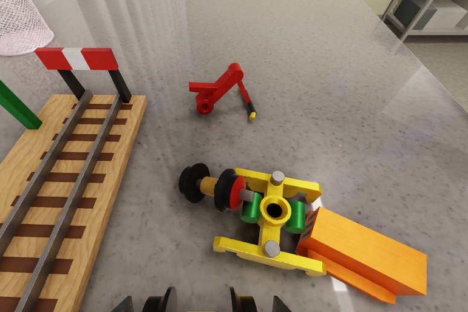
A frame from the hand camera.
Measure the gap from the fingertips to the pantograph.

17.7 centimeters

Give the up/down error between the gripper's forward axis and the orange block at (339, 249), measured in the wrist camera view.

1.0 centimeters up

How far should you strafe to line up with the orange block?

7.8 centimeters to the right

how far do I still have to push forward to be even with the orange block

2.9 centimeters

